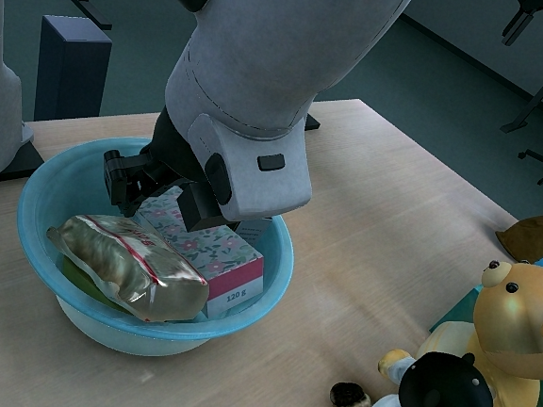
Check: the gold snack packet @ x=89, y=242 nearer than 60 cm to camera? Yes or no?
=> Yes.
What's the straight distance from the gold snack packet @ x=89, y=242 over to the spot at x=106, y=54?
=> 48.7 cm.
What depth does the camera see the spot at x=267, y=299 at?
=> 36.9 cm.
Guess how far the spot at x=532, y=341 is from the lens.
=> 34.9 cm.
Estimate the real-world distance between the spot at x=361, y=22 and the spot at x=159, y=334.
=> 23.2 cm.
